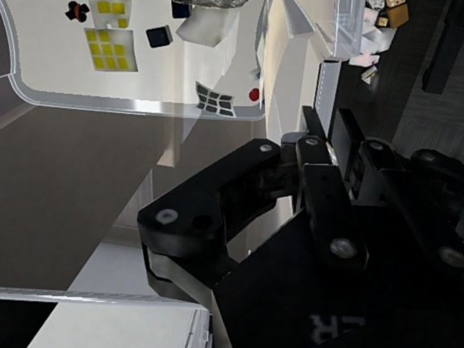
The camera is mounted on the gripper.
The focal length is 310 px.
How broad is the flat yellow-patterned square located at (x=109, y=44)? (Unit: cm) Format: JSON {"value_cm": 6.1}
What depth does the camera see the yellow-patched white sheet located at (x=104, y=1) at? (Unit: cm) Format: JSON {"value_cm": 39.9}
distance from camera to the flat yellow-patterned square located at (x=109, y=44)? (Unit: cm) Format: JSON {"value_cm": 42.6}
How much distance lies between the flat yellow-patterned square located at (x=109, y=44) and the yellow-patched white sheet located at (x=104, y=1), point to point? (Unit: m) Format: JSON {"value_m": 0.056}
